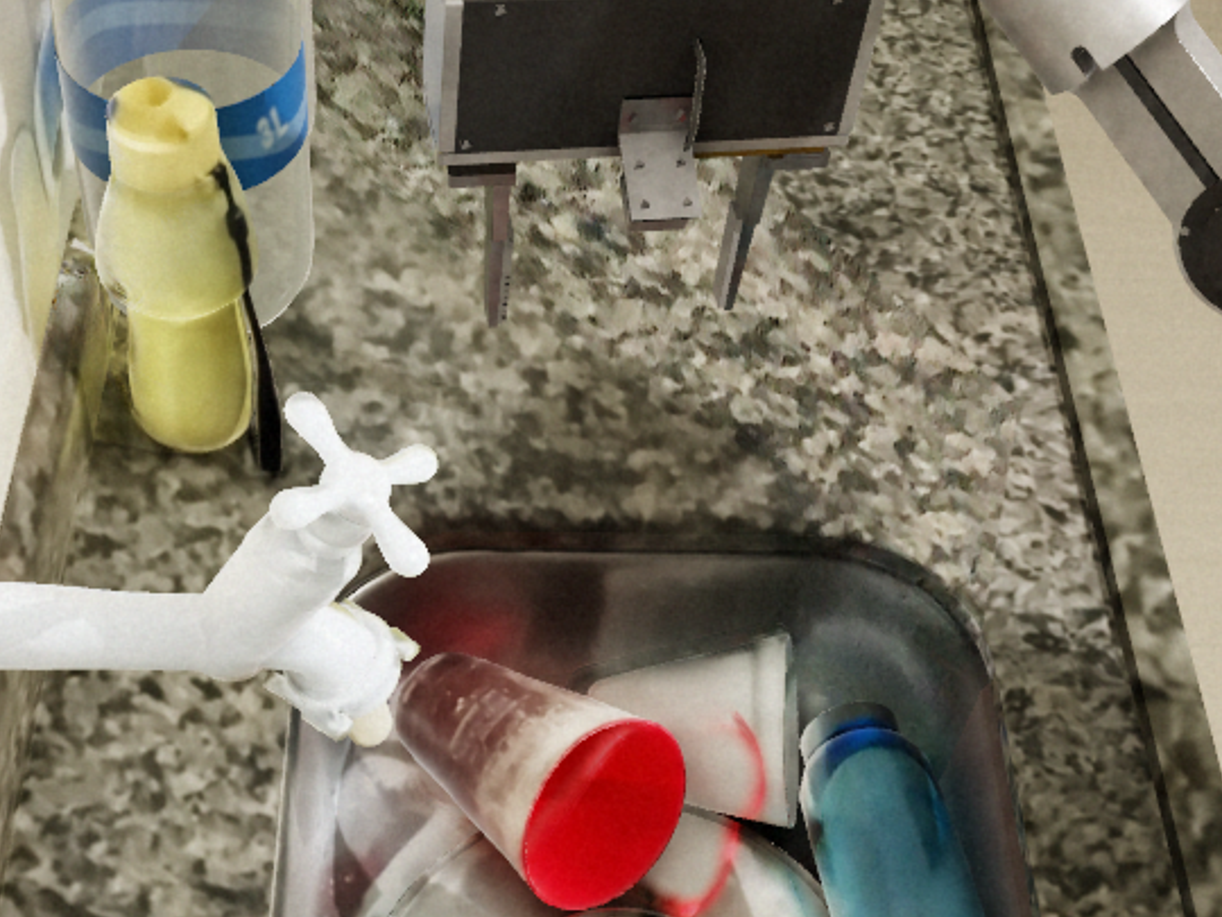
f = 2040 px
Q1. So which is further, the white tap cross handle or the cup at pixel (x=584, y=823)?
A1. Comparing how far the white tap cross handle and the cup at pixel (x=584, y=823) are from the camera, the farther is the cup.

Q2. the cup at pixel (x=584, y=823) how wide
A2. In reality, the cup at pixel (x=584, y=823) is 7.7 centimeters wide.

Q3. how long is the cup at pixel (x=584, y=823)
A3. At its longest, the cup at pixel (x=584, y=823) measures roughly 13.8 centimeters.

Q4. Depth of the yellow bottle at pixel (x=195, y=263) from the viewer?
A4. The z-distance from the camera to the yellow bottle at pixel (x=195, y=263) is 83.4 centimeters.

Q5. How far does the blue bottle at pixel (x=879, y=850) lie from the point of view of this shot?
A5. The camera is separated from the blue bottle at pixel (x=879, y=850) by 89.6 centimeters.

